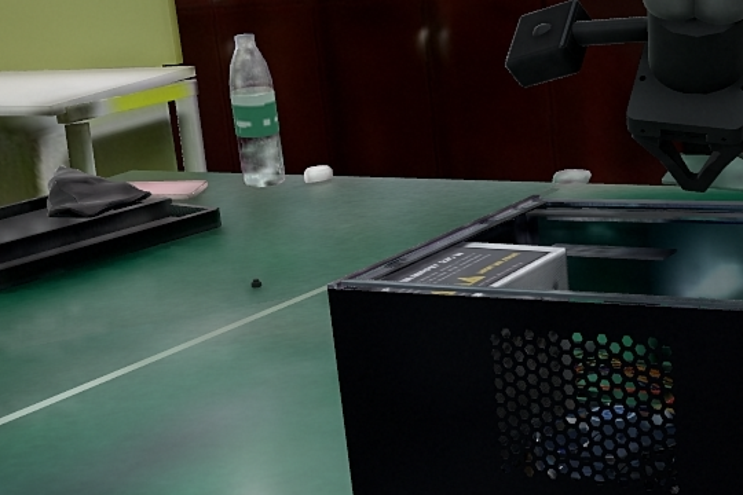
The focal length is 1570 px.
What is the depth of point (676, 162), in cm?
94.5
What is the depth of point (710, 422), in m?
0.839
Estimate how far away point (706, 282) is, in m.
1.112
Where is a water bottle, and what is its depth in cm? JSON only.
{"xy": [264, 168], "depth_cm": 226.4}
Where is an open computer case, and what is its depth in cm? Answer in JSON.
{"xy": [446, 319], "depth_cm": 90.7}
